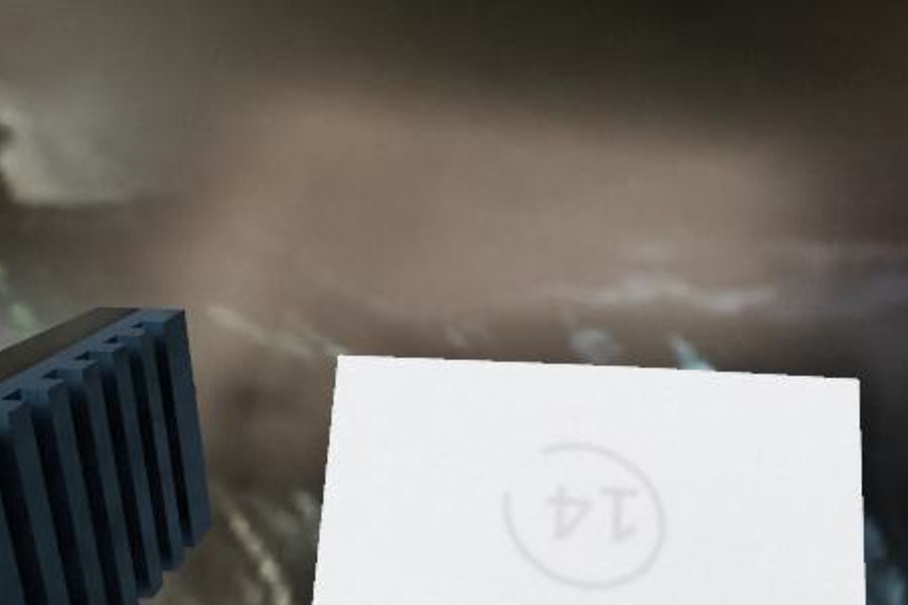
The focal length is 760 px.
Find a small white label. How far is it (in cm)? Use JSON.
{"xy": [686, 539], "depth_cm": 8.3}
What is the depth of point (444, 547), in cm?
8.4
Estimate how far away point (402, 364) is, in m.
0.09
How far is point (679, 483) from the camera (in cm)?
8.4
